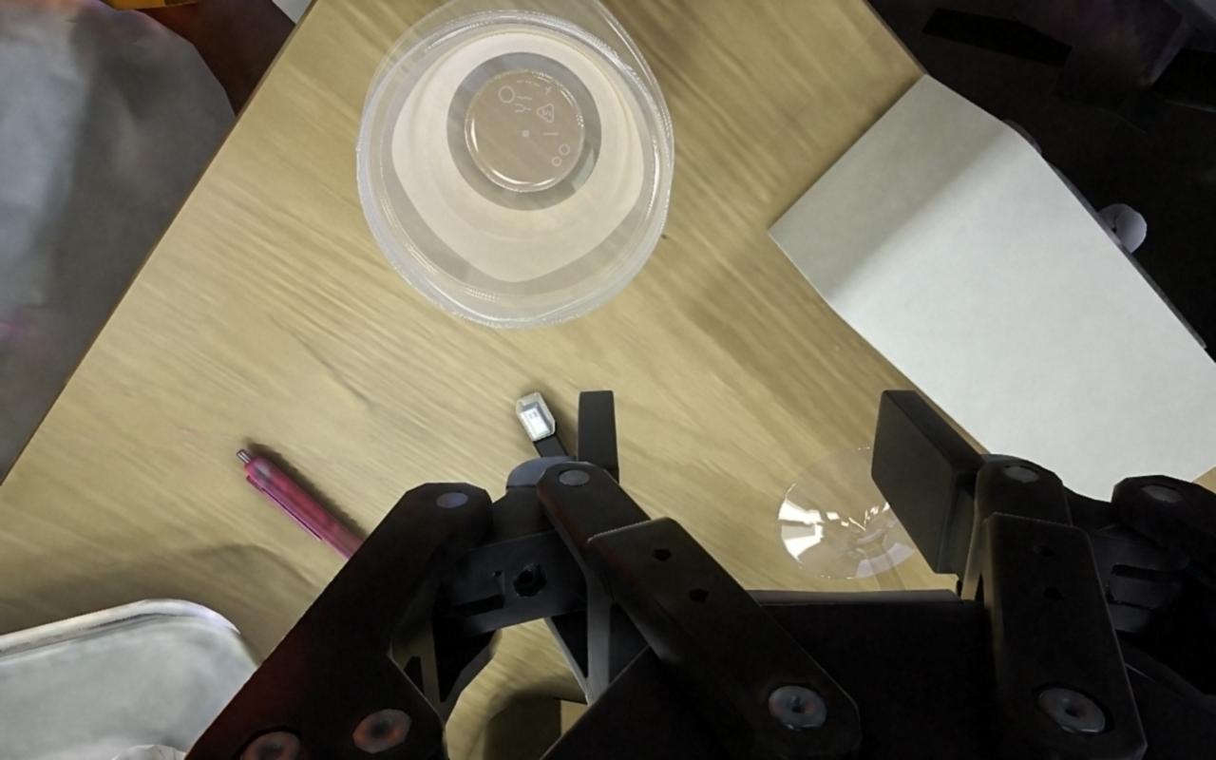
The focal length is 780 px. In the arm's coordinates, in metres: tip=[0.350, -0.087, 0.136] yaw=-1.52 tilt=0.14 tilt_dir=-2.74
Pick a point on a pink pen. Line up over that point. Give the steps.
Pink pen: at (294, 498)
Where the gripper would land: (663, 224)
Offset right in the image: about -0.158 m
Offset up in the image: about -0.116 m
Image right, in the arm's axes = (cos(yaw), sin(yaw)) = (cos(-1.52), sin(-1.52)) = (0.051, -0.999)
Image up, in the arm's axes = (-sin(yaw), cos(yaw)) = (0.999, 0.051)
Move = offset right * image right + offset up * image up = -0.158 * (0.051, -0.999) + (-0.116) * (0.999, 0.051) = (-0.124, 0.152) m
New position = tip + move = (0.350, -0.087) + (-0.124, 0.152) = (0.226, 0.065) m
Distance to move = sqrt((-0.124)^2 + 0.152^2) = 0.196 m
Already lined up (within 0.02 m)? 0.196 >= 0.02, so no
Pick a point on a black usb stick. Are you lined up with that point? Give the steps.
Black usb stick: at (542, 441)
Where the gripper would land: (663, 224)
Offset right in the image: about -0.050 m
Offset up in the image: about -0.090 m
Image right, in the arm's axes = (cos(yaw), sin(yaw)) = (cos(-1.52), sin(-1.52)) = (0.051, -0.999)
Image up, in the arm's axes = (-sin(yaw), cos(yaw)) = (0.999, 0.051)
Move = offset right * image right + offset up * image up = -0.050 * (0.051, -0.999) + (-0.090) * (0.999, 0.051) = (-0.092, 0.045) m
New position = tip + move = (0.350, -0.087) + (-0.092, 0.045) = (0.258, -0.042) m
Distance to move = sqrt((-0.092)^2 + 0.045^2) = 0.102 m
Lined up (within 0.02 m)? 0.102 >= 0.02, so no
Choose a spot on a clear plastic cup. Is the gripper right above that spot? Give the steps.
Clear plastic cup: at (553, 181)
Where the gripper would land: (663, 224)
Offset right in the image: about -0.041 m
Offset up in the image: about 0.017 m
Image right, in the arm's axes = (cos(yaw), sin(yaw)) = (cos(-1.52), sin(-1.52)) = (0.051, -0.999)
Image up, in the arm's axes = (-sin(yaw), cos(yaw)) = (0.999, 0.051)
Move = offset right * image right + offset up * image up = -0.041 * (0.051, -0.999) + 0.017 * (0.999, 0.051) = (0.015, 0.042) m
New position = tip + move = (0.350, -0.087) + (0.015, 0.042) = (0.365, -0.045) m
Distance to move = sqrt(0.015^2 + 0.042^2) = 0.045 m
Lined up (within 0.02 m)? 0.045 >= 0.02, so no
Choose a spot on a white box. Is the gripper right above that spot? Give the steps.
White box: at (1024, 260)
Where the gripper would land: (663, 224)
Offset right in the image: about 0.109 m
Offset up in the image: about 0.004 m
Image right, in the arm's axes = (cos(yaw), sin(yaw)) = (cos(-1.52), sin(-1.52)) = (0.051, -0.999)
Image up, in the arm's axes = (-sin(yaw), cos(yaw)) = (0.999, 0.051)
Move = offset right * image right + offset up * image up = 0.109 * (0.051, -0.999) + 0.004 * (0.999, 0.051) = (0.010, -0.109) m
New position = tip + move = (0.350, -0.087) + (0.010, -0.109) = (0.360, -0.196) m
Distance to move = sqrt(0.010^2 + (-0.109)^2) = 0.109 m
Lined up (within 0.02 m)? 0.109 >= 0.02, so no
